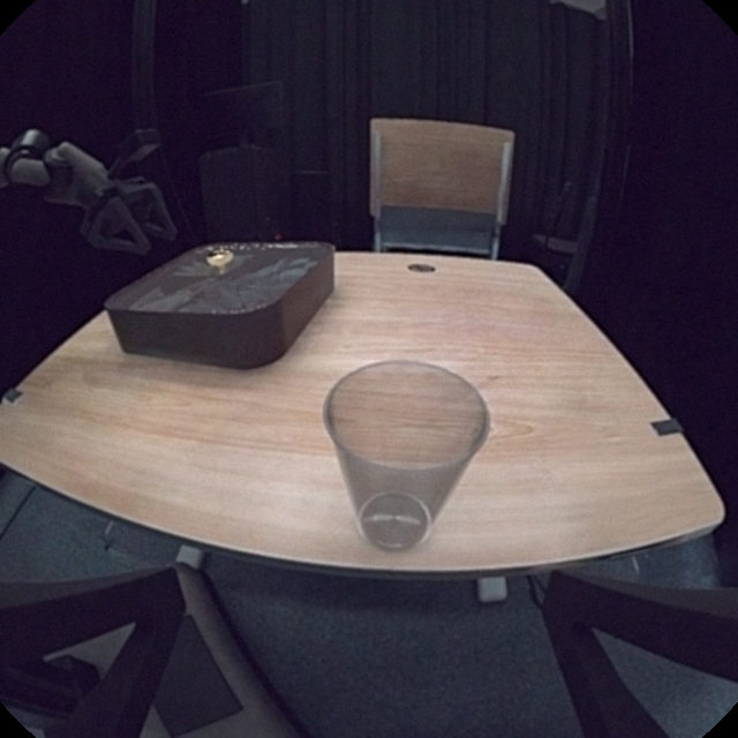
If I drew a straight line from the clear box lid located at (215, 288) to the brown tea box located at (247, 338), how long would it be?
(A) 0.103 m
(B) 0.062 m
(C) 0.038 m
A
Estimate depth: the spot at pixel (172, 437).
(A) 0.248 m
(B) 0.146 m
A
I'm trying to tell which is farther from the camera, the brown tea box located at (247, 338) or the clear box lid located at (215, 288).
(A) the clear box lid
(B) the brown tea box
A
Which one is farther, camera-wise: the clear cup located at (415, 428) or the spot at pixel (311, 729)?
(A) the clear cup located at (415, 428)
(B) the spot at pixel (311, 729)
B
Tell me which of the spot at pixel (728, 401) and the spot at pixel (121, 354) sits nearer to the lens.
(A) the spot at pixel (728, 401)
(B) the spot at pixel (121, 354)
B
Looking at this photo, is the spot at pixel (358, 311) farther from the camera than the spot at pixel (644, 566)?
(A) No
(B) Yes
A
